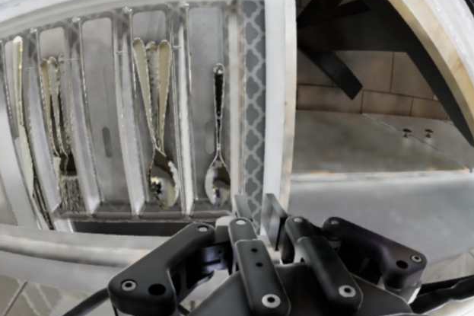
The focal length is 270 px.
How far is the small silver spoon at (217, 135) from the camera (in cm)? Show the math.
True size ≈ 17.5 cm
Endpoints: (217, 63), (217, 206)
Apparent size = 206 - 63 = 143 px
Distance from the camera = focal length × true size / apparent size = 270 × 17.5 / 143 = 33.0 cm
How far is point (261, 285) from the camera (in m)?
0.076
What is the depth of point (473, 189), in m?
0.330
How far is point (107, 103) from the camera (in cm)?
29.7
